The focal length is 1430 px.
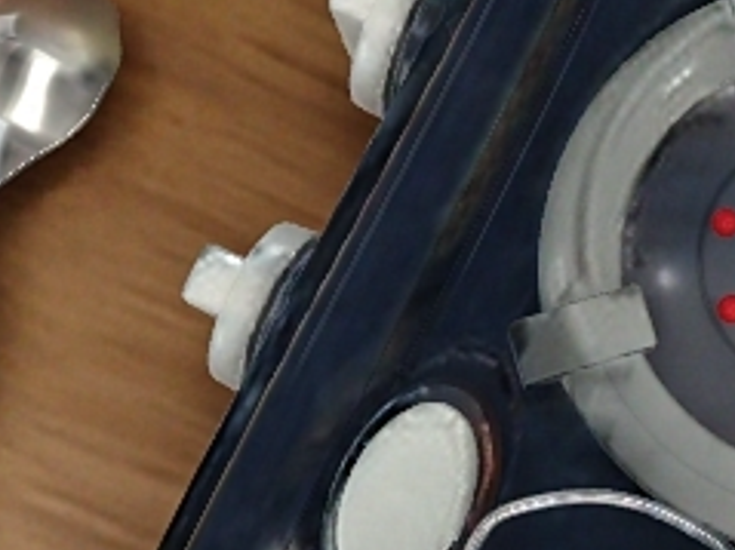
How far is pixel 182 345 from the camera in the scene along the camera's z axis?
0.248m

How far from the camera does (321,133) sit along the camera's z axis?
252mm

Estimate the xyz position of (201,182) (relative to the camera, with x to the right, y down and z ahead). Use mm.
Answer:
(-28, -16, 253)

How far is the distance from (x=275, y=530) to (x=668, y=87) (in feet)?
0.265

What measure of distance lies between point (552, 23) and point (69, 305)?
0.326ft

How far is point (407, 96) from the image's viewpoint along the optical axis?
21.2 centimetres

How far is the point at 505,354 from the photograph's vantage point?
19.8cm

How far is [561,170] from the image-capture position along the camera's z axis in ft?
0.645

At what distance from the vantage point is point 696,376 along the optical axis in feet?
0.622

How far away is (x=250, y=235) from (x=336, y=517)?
2.77 inches

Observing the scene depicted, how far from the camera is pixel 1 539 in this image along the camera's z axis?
9.68 inches

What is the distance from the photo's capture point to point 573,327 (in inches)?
7.47

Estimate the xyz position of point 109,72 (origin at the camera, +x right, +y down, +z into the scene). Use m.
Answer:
(-0.042, -0.033, 0.249)
